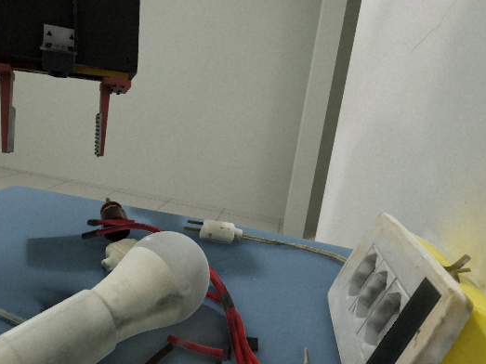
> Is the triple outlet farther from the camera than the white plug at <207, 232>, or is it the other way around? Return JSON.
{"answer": "white plug"}
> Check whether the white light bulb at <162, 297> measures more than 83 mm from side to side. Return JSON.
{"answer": false}
